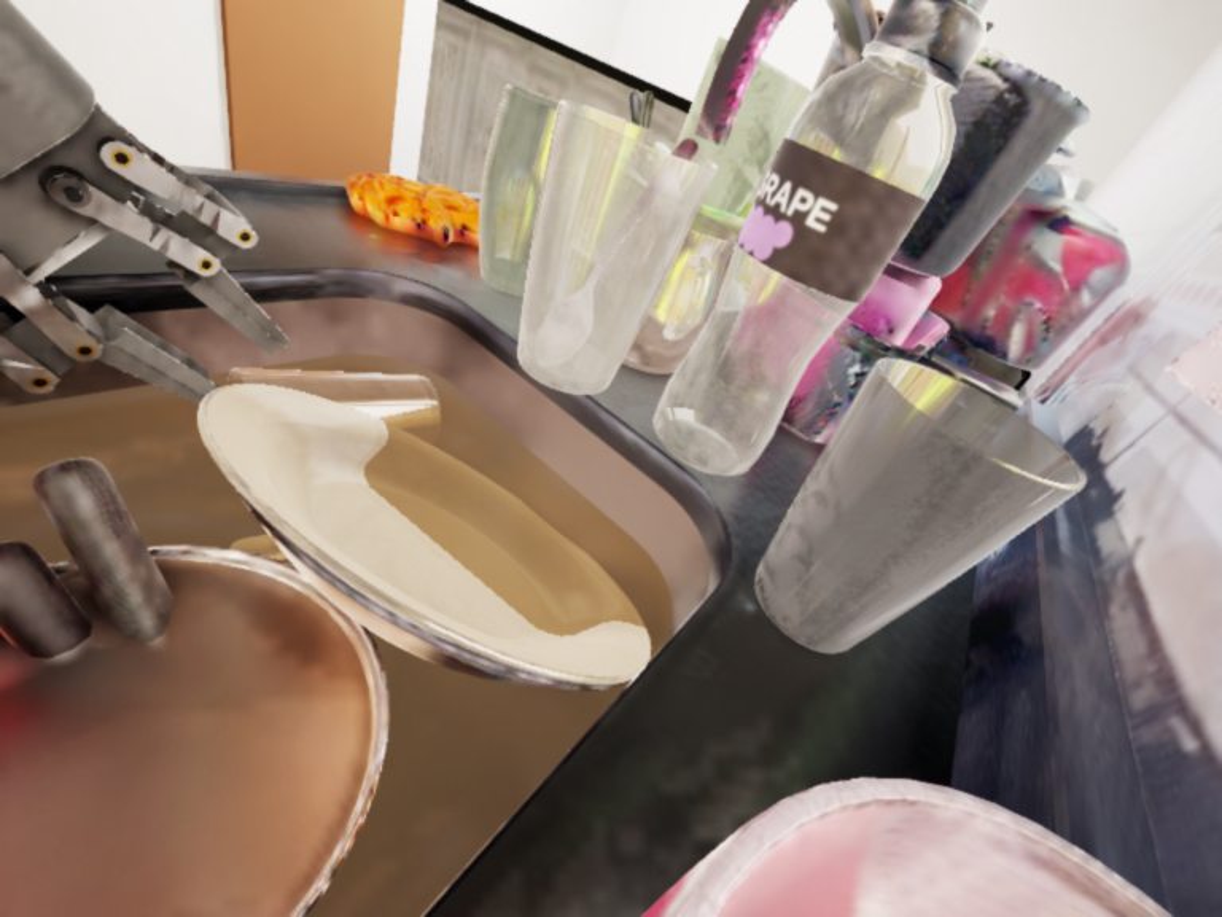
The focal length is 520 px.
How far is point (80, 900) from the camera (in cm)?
12.0
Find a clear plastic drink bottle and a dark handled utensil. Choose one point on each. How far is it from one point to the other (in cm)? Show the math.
Clear plastic drink bottle: at (826, 249), depth ≈ 21.6 cm
Dark handled utensil: at (81, 484), depth ≈ 15.7 cm
Difference across the image ≈ 26.4 cm
Depth difference = 21.6 - 15.7 = 5.9 cm
Straight-line distance = sqrt(difference across the image^2 + depth difference^2) = sqrt(26.4^2 + 5.9^2) = 27.1 cm
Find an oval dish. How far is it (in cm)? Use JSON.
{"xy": [299, 481], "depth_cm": 23.4}
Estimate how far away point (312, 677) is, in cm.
17.2
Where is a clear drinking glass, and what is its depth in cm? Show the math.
Pixel: (595, 303)
Opposite edges: (530, 375), (642, 125)
Span in the image = sqrt((642 - 530)^2 + (375 - 125)^2) = 274 px
Real span ≈ 14.9 cm
Depth = focal length * real span / span in the image = 520 * 14.9 / 274 = 28.3 cm
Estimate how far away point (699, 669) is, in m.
0.191
